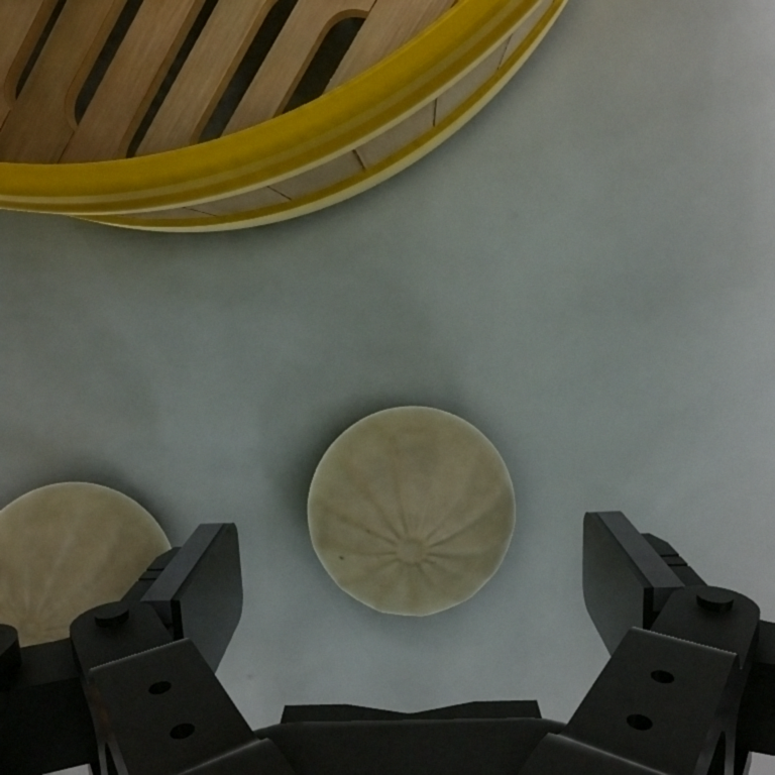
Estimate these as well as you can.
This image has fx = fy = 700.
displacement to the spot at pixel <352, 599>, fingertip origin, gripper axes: left 16 millimeters, down 33 millimeters, forward 42 millimeters
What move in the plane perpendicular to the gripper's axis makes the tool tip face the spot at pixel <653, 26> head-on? right 58 millimeters, up 118 millimeters
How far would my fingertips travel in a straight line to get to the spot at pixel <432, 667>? approx. 68 millimeters
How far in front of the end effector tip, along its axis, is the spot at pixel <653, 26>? approx. 41 millimeters
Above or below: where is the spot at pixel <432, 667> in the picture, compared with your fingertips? below
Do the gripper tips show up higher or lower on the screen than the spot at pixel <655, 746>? higher
